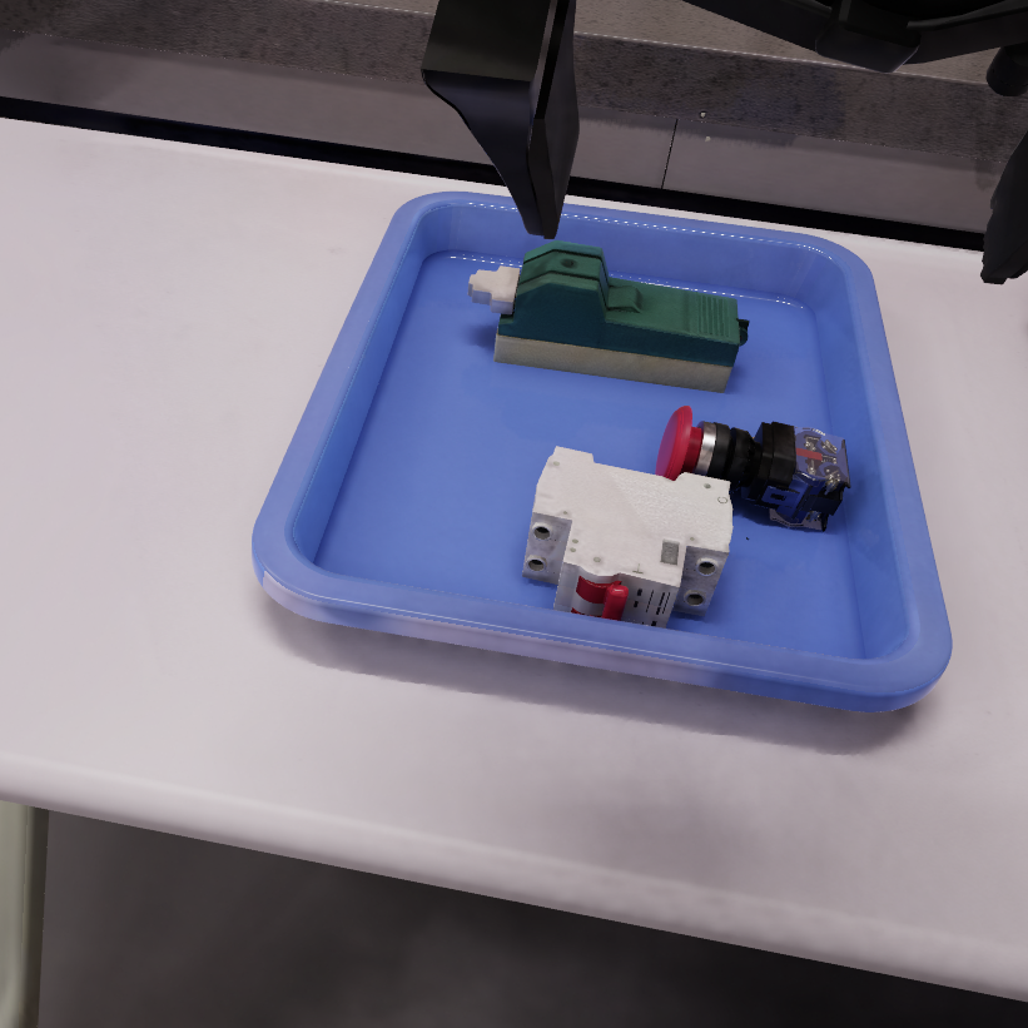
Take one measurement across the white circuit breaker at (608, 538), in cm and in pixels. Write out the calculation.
Actual size ≈ 7.5 cm
Endpoints: (530, 523), (724, 562)
Size in pixels = √((724 - 530)² + (562 - 523)²) = 198 px
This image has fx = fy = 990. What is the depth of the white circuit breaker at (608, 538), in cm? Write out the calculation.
Distance = focal length × actual size / size in pixels = 990 × 7.5 / 198 = 37.5 cm
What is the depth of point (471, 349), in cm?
51.1
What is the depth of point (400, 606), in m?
0.35
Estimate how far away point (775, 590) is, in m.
0.41
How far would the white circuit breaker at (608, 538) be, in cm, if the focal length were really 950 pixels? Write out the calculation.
Distance = focal length × actual size / size in pixels = 950 × 7.5 / 198 = 36.0 cm
